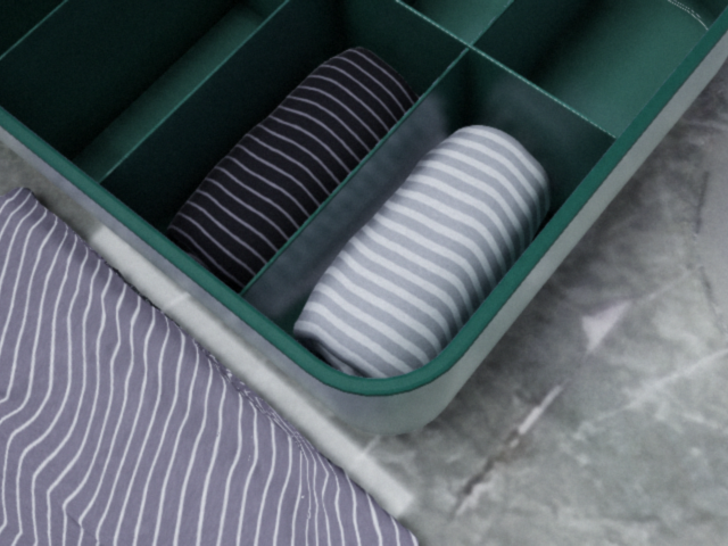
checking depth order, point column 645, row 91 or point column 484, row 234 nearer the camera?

point column 484, row 234

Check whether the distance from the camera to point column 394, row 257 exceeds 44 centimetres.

no

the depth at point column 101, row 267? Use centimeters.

about 32.2 centimetres

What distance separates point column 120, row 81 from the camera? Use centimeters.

about 33.8 centimetres

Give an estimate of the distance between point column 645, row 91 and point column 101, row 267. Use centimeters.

about 22.4 centimetres

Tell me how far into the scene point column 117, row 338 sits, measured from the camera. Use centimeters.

about 31.1 centimetres

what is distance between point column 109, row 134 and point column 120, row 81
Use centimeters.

about 2.3 centimetres

